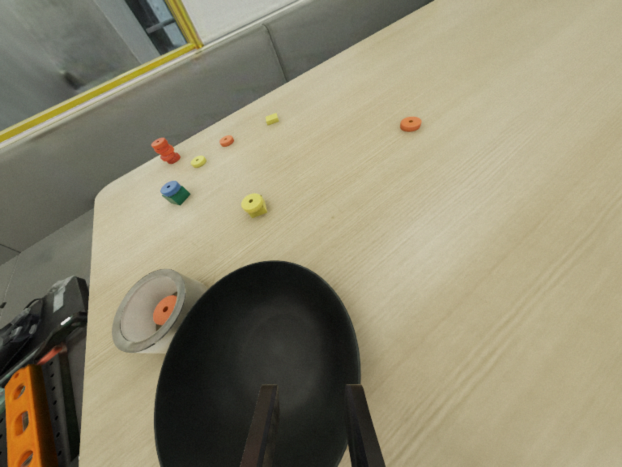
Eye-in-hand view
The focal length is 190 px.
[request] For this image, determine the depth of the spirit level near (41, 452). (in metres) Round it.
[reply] 0.25 m
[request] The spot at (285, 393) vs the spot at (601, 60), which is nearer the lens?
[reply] The spot at (285, 393)
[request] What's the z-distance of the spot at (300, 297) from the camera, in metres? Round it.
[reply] 0.23 m
